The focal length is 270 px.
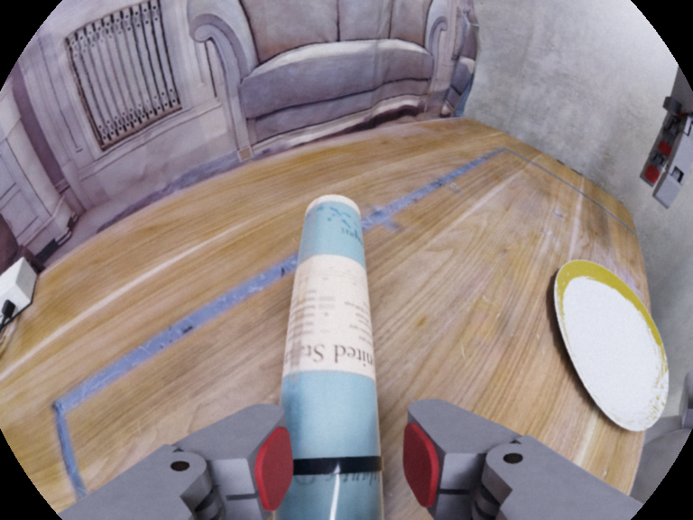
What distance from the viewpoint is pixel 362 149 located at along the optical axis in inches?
19.81

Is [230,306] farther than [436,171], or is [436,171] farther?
[436,171]

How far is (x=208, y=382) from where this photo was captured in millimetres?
180

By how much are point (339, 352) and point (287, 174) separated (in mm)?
341

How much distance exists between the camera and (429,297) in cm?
25.4

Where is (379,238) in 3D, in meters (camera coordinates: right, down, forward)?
(0.039, -0.025, 0.311)

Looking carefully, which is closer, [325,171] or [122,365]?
[122,365]

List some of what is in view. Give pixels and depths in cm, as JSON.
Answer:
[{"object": "white plate", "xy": [597, 329], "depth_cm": 22.0}]

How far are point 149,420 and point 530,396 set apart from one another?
32.7cm

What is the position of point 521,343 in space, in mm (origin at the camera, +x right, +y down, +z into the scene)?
(174, 83, 216)

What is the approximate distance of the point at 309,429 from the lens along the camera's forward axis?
0.382 feet

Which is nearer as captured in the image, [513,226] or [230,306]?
[230,306]

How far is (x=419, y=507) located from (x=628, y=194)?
3.406 feet

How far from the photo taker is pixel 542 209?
40.5 centimetres

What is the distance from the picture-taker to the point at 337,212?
9.57 inches

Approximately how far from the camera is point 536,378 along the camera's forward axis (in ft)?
0.618

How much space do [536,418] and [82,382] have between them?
428mm

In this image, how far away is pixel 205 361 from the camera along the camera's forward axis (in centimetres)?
19.2
